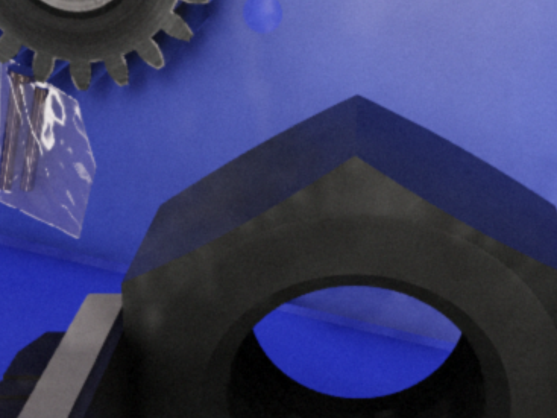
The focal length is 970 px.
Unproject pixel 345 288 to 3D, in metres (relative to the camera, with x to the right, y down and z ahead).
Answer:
(0.015, 0.018, 0.219)

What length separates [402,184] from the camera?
0.106 m

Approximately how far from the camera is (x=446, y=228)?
0.105 metres

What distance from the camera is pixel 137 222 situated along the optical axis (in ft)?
0.710

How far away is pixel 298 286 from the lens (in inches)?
4.32

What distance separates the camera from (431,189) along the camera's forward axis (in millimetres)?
109

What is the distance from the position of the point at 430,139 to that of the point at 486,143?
0.265 feet

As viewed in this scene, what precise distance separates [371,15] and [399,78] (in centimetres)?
1.4

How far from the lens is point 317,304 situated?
8.71 inches

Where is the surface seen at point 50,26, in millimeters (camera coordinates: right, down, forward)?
(-40, -32, 179)

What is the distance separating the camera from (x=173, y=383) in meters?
0.115

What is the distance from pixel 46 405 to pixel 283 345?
0.110 meters

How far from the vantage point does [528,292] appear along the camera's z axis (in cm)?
10.7

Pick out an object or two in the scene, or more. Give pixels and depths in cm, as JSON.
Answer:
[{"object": "big gear", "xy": [99, 29], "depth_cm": 17.8}, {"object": "big black nut", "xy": [354, 157], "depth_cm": 10.6}]
